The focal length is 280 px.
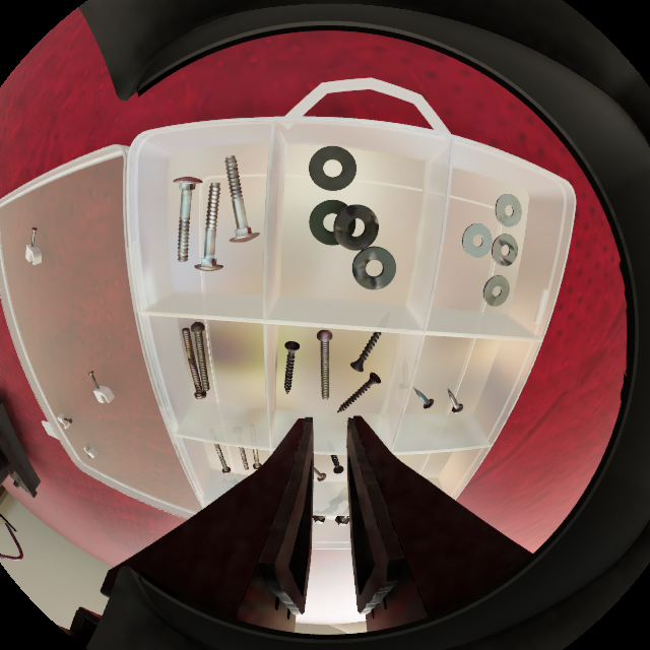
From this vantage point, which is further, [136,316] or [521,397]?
[521,397]

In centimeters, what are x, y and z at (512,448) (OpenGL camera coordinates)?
(13.3, -8.8, -15.2)

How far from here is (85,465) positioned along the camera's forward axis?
0.172 m

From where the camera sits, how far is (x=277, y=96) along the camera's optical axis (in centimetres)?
7.6

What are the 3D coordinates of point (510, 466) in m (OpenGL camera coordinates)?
(0.144, -0.110, -0.162)

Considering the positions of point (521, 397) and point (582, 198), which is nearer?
point (582, 198)

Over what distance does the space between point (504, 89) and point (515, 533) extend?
467 millimetres

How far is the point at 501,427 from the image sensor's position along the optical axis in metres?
0.104

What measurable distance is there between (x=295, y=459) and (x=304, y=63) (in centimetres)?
13.0

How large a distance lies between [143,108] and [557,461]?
37.2 centimetres

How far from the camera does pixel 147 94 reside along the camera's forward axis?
7.1cm

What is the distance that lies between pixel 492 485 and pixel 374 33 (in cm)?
25.8

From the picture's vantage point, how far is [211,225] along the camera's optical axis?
3.49 inches

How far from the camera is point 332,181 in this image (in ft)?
0.282

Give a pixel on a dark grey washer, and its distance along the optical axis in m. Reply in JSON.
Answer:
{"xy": [354, 243], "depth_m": 0.093}

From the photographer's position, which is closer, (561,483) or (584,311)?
(584,311)

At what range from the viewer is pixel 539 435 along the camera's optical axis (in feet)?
0.489

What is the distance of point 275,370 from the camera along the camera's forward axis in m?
0.118

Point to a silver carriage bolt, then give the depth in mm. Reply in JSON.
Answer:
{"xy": [212, 200], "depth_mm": 86}

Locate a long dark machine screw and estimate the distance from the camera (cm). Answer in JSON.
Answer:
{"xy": [325, 336], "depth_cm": 10.6}
